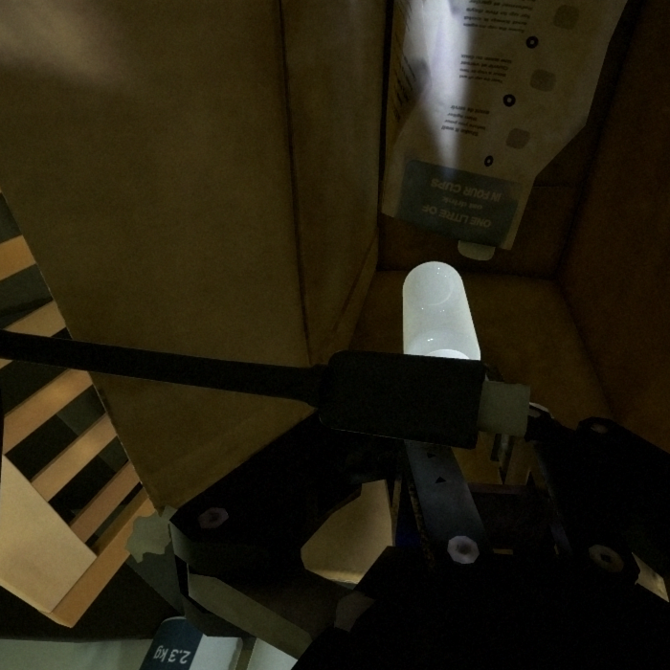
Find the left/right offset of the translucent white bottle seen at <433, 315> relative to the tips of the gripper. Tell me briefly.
0.3 cm left, approximately.
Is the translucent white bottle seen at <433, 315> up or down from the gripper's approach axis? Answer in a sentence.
It's up.
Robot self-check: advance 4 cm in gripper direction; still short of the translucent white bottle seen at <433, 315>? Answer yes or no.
no
